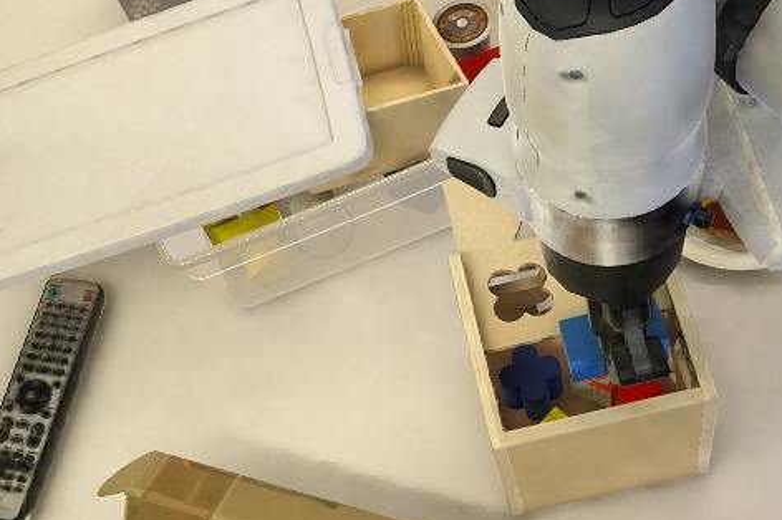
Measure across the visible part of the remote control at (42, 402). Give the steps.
Physical span ≈ 5.3 cm
Opposite edges: (6, 389), (67, 412)
Apparent span = √((67 - 6)² + (412 - 389)²) = 65 px
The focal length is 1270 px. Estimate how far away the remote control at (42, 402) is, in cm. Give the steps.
Depth = focal length · physical span / apparent span = 1270 · 5.3 / 65 = 103.6 cm
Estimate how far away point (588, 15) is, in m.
0.465
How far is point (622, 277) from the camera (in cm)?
62.9
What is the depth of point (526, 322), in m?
0.811
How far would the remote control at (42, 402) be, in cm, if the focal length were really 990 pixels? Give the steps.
Depth = focal length · physical span / apparent span = 990 · 5.3 / 65 = 80.7 cm
